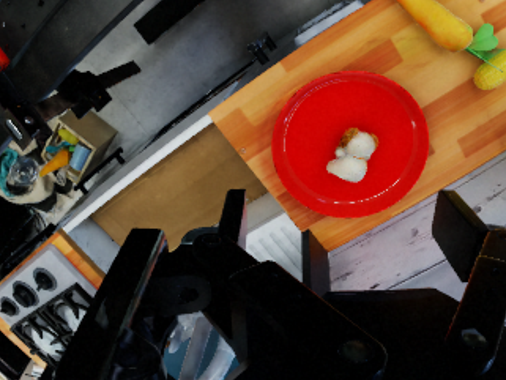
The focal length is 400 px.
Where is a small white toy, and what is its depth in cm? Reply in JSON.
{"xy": [357, 158], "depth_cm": 44.3}
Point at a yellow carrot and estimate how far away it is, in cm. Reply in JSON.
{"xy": [421, 13], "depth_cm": 37.8}
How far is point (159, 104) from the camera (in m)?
1.049
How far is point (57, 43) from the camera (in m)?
0.271
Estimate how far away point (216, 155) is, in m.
0.590
